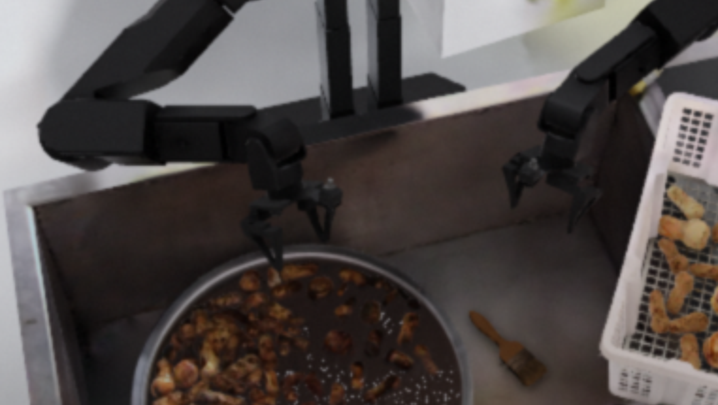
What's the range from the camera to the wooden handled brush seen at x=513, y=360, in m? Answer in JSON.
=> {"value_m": 2.21}
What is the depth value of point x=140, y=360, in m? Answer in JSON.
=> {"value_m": 2.07}
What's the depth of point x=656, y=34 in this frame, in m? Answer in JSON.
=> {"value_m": 1.89}
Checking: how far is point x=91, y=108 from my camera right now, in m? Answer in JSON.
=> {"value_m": 1.84}
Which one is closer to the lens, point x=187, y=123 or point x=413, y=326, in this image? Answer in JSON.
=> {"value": "point x=187, y=123"}
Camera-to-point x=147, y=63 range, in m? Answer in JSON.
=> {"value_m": 1.85}
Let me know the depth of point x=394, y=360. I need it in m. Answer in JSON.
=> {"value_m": 2.08}
